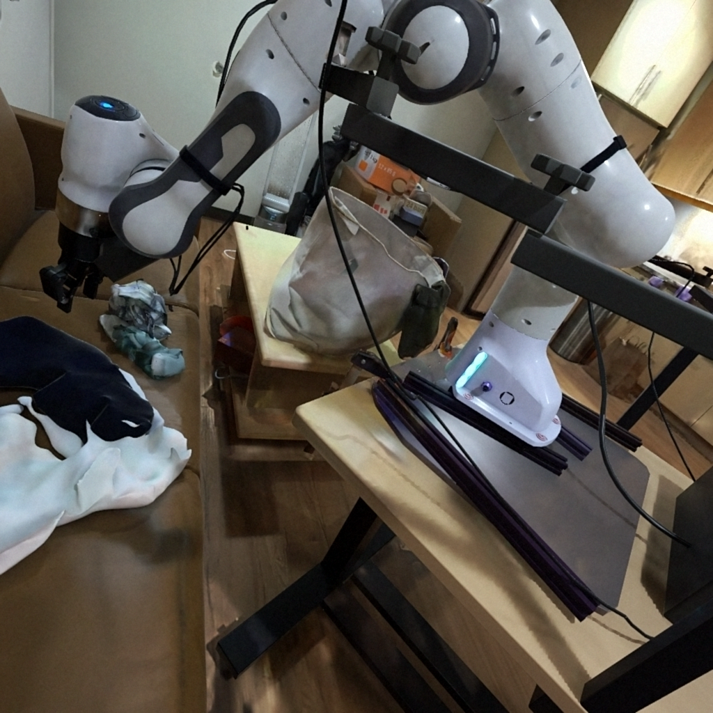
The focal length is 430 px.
Depth comparison of the white garment at <152, 461> and the dark olive cloth at <428, 315>: the farther is the dark olive cloth.
Relative to the camera, pixel <318, 279> sits at a depth of 127.8 centimetres.
The white garment at <152, 461> lies at a distance from pixel <463, 87> of about 72.6 centimetres.
The dark navy garment at <76, 395> lies at roughly 74.3 centimetres from the camera.
The segment joining the dark navy garment at <76, 395> and the dark olive cloth at <428, 315> has a length of 86.9 centimetres.
From the look of it, pixel <463, 87> is 45.7 centimetres from the camera.
